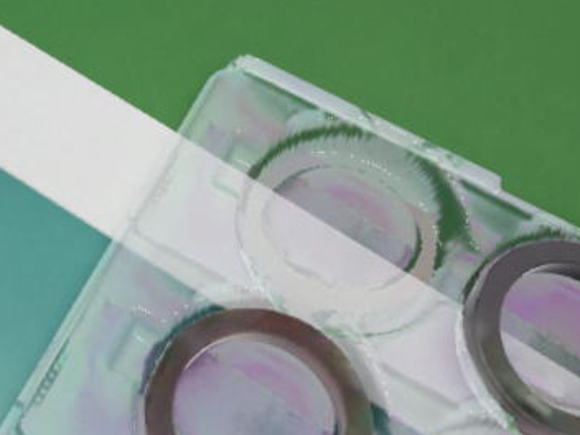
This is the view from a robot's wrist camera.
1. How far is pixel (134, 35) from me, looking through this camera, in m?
The depth is 0.285 m.
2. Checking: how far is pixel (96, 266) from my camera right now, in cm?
About 24.8 cm.
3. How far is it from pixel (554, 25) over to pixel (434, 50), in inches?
About 1.7 in, straight-line.
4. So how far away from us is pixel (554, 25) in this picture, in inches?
About 12.9 in.
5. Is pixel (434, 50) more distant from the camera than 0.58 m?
no
